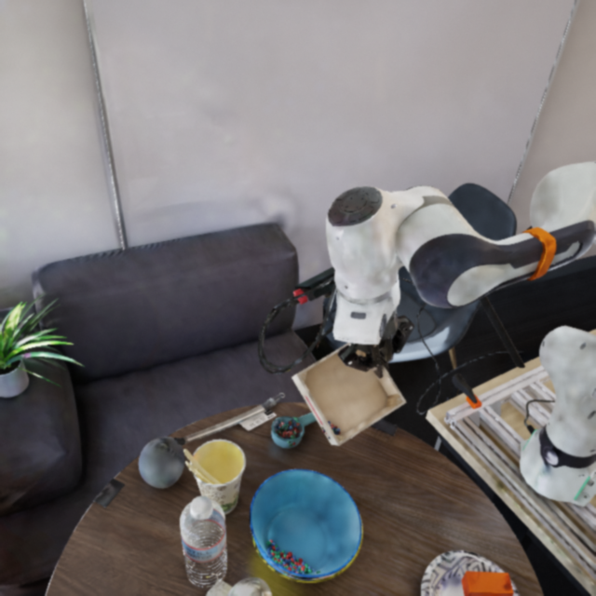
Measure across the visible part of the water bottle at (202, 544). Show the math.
True span ≈ 6.2 cm
Edges: (182, 546), (226, 543)
Apparent span = sqrt((226 - 182)^2 + (546 - 543)^2) = 44 px
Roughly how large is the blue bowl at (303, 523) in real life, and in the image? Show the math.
True span ≈ 17.5 cm
Edges: (249, 523), (361, 523)
Apparent span = 361 - 249 = 112 px
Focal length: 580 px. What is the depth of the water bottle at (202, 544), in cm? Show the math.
Distance = focal length * true span / apparent span = 580 * 6.2 / 44 = 81.7 cm
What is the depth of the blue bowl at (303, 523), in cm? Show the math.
Distance = focal length * true span / apparent span = 580 * 17.5 / 112 = 90.6 cm
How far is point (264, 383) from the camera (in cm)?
206.3
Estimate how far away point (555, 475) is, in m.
1.246
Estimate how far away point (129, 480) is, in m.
1.025
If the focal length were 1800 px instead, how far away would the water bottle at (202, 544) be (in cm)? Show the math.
Distance = focal length * true span / apparent span = 1800 * 6.2 / 44 = 253.6 cm
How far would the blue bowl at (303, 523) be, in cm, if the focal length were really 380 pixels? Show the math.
Distance = focal length * true span / apparent span = 380 * 17.5 / 112 = 59.4 cm
